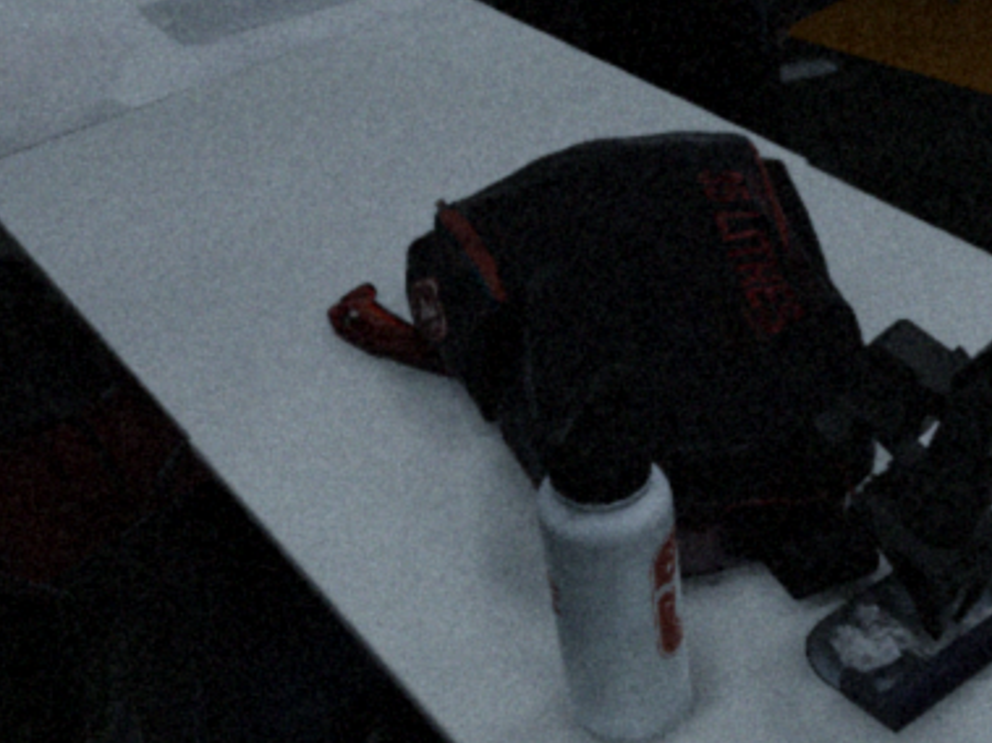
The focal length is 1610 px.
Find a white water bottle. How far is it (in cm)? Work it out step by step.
Location: (587, 545)
Opposite edges: (552, 615), (680, 599)
Size in the image = sqrt((680 - 552)^2 + (615 - 599)^2) = 129 px
True size ≈ 8.8 cm
Depth = focal length * true size / size in the image = 1610 * 8.8 / 129 = 109.8 cm
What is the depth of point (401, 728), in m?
2.194
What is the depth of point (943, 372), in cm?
104.0
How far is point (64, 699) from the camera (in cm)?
135.3
